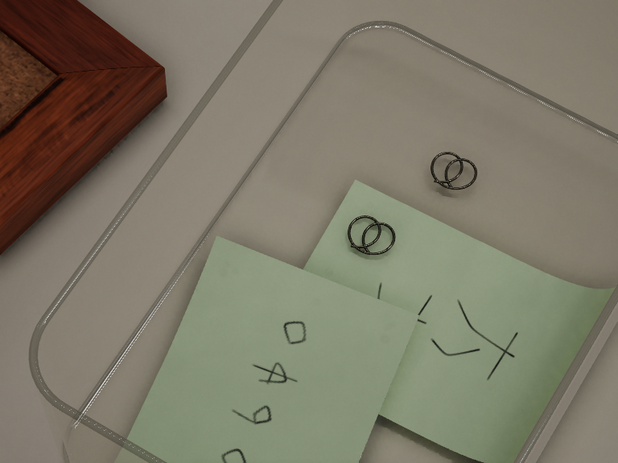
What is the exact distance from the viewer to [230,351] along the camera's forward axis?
1.470 feet

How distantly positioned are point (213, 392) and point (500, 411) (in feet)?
0.216

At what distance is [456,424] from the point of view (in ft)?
1.451

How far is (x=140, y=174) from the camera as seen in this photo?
47.4 centimetres

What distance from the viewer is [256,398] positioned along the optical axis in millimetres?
443

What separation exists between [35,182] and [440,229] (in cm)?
9.7

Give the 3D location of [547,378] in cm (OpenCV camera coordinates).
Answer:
(5.5, 3.4, 44.3)

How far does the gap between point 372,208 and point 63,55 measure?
0.276ft

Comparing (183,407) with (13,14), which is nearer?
(183,407)

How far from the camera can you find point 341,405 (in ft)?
1.450

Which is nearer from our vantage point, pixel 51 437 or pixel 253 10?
pixel 51 437

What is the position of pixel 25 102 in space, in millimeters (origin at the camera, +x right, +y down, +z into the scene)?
(-69, -31, 467)

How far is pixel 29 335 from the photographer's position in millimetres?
454

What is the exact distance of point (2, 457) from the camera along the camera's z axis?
440 mm

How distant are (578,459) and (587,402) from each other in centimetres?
1.4

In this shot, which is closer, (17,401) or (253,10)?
(17,401)

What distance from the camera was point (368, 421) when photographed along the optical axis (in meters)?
0.440

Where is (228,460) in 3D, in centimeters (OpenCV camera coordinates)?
(-1.8, 5.2, 43.7)

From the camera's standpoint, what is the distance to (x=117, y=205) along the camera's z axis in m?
0.470

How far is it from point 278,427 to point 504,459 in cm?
5.2
